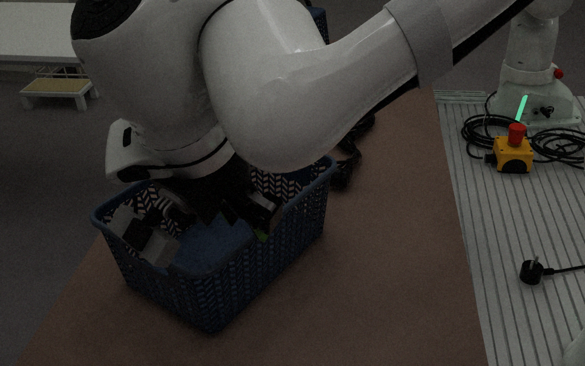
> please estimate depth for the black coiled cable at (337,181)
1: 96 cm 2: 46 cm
1: 96 cm
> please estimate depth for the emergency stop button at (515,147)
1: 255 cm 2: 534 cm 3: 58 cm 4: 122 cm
4: 122 cm
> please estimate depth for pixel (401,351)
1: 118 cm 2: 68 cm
2: 68 cm
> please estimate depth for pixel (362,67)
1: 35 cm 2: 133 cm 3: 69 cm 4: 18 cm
1: 35 cm
